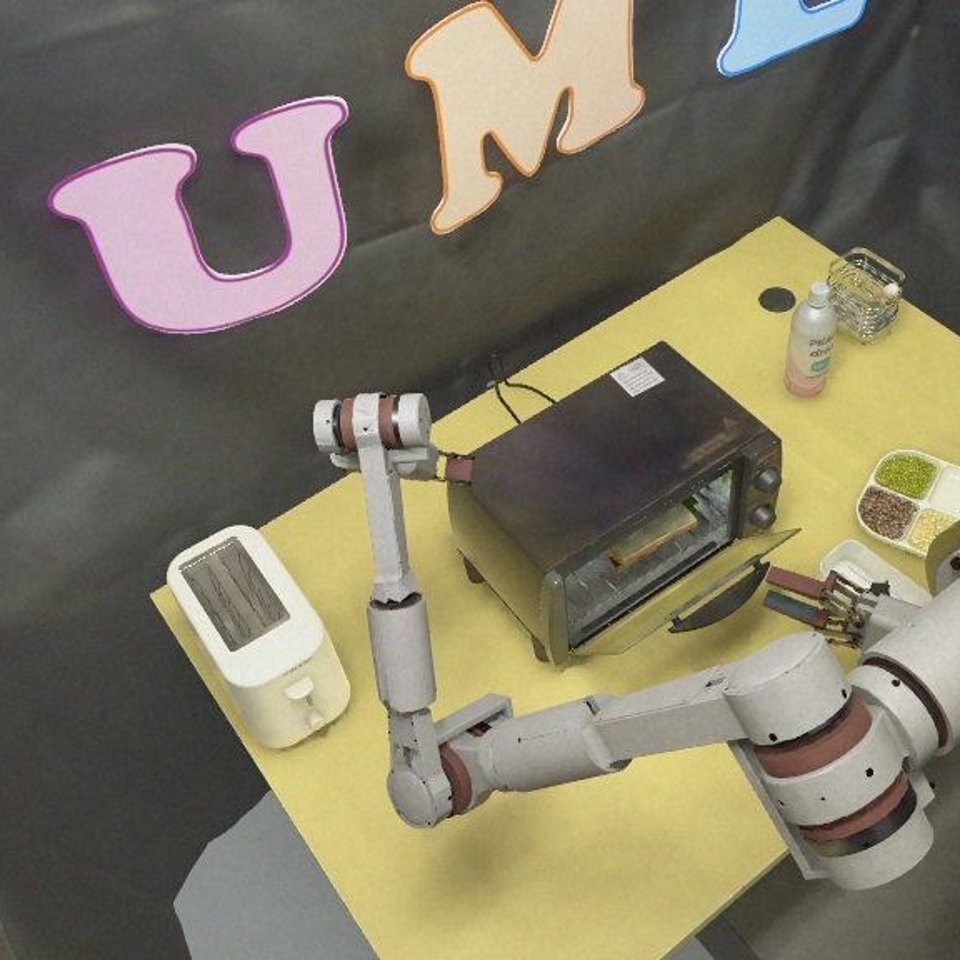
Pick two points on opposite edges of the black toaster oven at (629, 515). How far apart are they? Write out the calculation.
True size ≈ 40.0 cm
Edges: (496, 594), (773, 432)
Apparent size = √((773 - 496)² + (594 - 432)²) = 321 px
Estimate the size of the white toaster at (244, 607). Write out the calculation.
True size ≈ 27.4 cm
Edges: (203, 540), (318, 729)
Apparent size = √((318 - 203)² + (729 - 540)²) = 221 px
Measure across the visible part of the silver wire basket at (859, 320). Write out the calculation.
True size ≈ 13.6 cm
Edges: (852, 338), (871, 251)
Apparent size = √((871 - 852)² + (338 - 251)²) = 89 px
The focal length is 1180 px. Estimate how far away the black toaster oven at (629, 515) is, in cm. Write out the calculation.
Distance = focal length × true size / apparent size = 1180 × 40.0 / 321 = 147.0 cm
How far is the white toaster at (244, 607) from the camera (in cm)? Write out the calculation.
Distance = focal length × true size / apparent size = 1180 × 27.4 / 221 = 146.3 cm
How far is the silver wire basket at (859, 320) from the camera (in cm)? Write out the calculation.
Distance = focal length × true size / apparent size = 1180 × 13.6 / 89 = 180.3 cm
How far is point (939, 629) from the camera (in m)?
0.88
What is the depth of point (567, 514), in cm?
141.0
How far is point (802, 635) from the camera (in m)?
0.87
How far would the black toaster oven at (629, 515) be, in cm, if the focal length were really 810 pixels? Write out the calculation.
Distance = focal length × true size / apparent size = 810 × 40.0 / 321 = 100.9 cm
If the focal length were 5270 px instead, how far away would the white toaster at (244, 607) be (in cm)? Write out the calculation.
Distance = focal length × true size / apparent size = 5270 × 27.4 / 221 = 653.4 cm
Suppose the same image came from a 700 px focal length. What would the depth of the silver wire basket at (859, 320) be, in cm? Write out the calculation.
Distance = focal length × true size / apparent size = 700 × 13.6 / 89 = 107.0 cm
